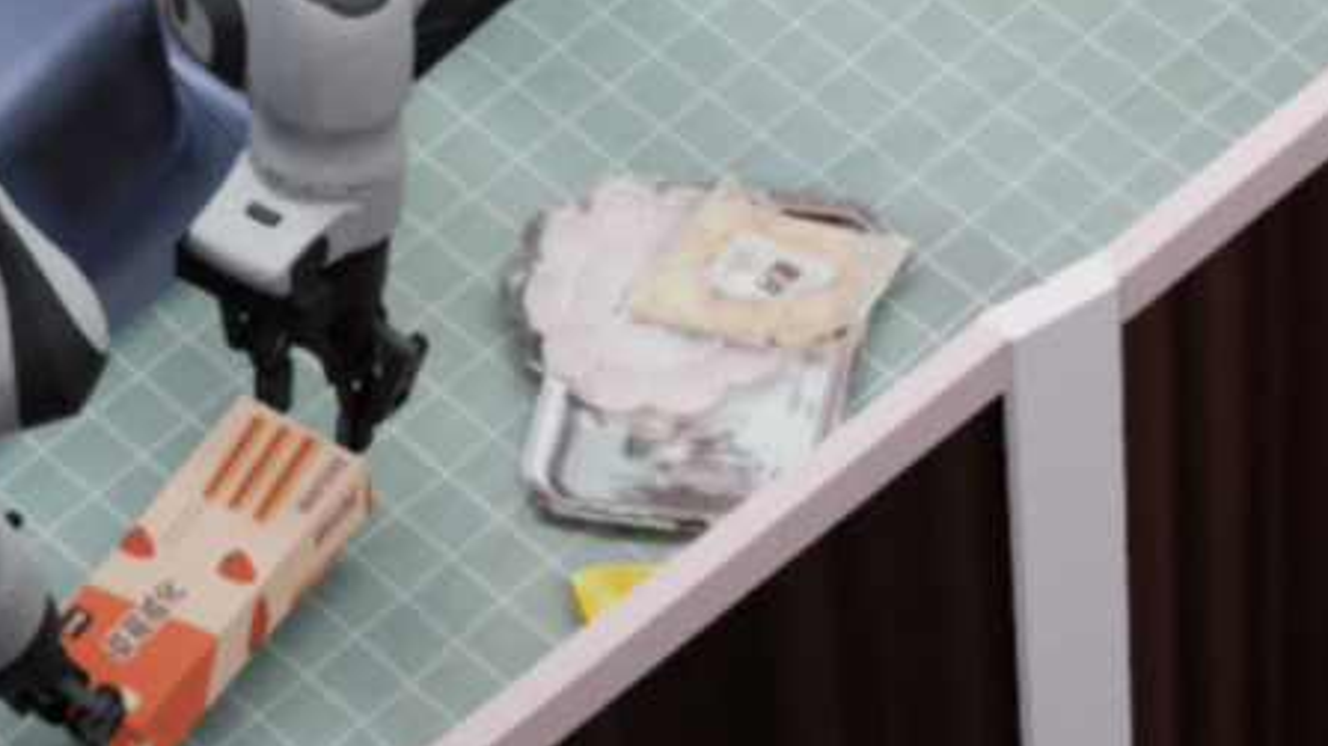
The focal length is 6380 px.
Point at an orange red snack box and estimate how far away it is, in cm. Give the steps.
Pixel: (265, 515)
Endpoints: (136, 523), (268, 632)
Size in the image = sqrt((268 - 136)^2 + (632 - 523)^2) = 171 px
Physical size: about 9.7 cm
Distance = focal length * physical size / size in the image = 6380 * 9.7 / 171 = 361.9 cm
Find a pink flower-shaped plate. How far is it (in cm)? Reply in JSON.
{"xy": [574, 251], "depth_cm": 380.7}
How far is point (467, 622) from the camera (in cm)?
367.2
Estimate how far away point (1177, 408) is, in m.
2.630
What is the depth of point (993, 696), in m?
2.689
